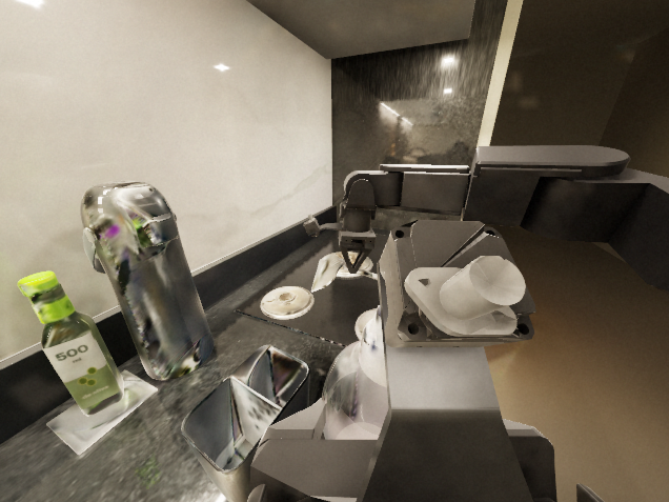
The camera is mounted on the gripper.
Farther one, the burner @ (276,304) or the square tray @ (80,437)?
the burner

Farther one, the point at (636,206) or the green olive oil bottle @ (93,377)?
the green olive oil bottle @ (93,377)

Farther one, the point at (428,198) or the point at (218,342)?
the point at (218,342)

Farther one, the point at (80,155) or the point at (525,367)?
the point at (525,367)

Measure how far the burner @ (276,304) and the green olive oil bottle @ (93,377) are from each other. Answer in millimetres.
about 313 mm

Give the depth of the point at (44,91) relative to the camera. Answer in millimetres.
about 315 mm

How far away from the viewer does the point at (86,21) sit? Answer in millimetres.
about 339 mm

